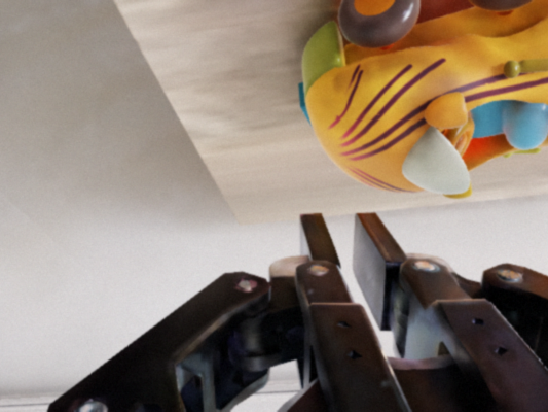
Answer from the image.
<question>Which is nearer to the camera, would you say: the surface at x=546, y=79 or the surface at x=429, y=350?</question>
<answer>the surface at x=429, y=350</answer>
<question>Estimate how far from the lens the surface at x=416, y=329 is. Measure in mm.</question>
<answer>118 millimeters</answer>
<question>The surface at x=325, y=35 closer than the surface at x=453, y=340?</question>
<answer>no</answer>
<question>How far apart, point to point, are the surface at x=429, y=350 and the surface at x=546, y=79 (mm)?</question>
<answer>115 millimeters</answer>
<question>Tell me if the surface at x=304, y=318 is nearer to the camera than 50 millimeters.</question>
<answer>no</answer>
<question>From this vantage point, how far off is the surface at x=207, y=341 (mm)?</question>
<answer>104 millimeters</answer>
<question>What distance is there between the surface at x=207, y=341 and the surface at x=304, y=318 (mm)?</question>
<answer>22 millimeters</answer>
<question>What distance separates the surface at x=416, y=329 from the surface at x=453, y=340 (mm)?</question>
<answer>21 millimeters</answer>
